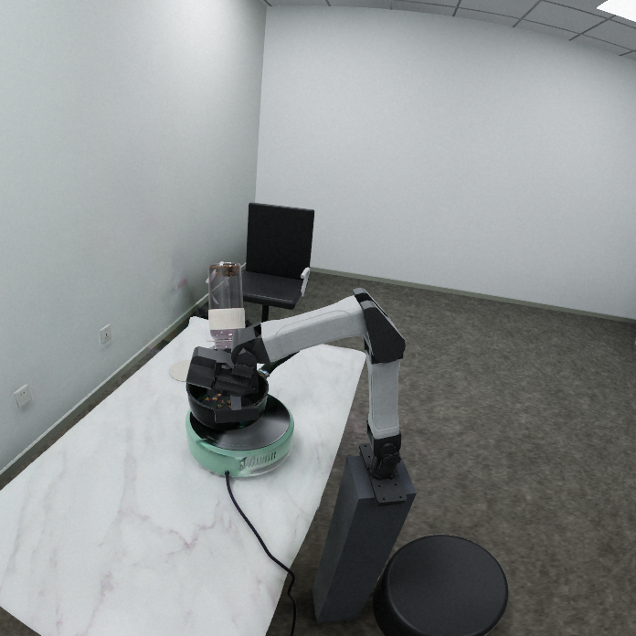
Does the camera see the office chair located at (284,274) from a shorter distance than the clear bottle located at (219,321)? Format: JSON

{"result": false}

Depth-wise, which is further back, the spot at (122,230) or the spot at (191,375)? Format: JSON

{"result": "spot at (122,230)"}

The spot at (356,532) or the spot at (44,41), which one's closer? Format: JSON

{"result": "spot at (356,532)"}

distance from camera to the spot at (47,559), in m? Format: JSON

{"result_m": 0.595}

